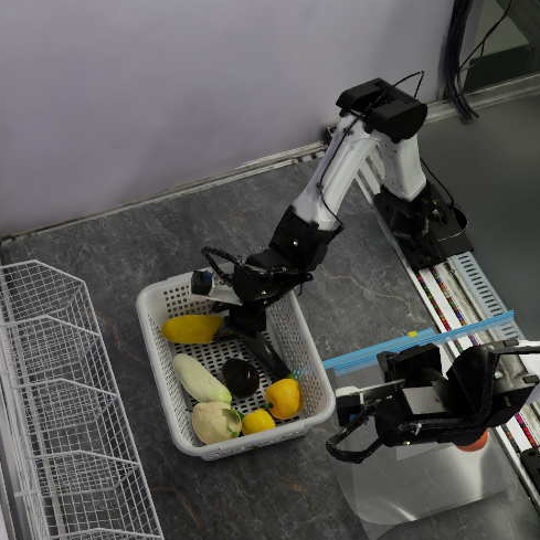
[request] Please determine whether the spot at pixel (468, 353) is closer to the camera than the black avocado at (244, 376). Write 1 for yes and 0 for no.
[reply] 1
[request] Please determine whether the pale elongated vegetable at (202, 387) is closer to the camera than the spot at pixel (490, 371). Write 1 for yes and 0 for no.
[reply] 0
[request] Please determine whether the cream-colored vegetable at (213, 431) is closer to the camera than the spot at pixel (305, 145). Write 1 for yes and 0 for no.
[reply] 1
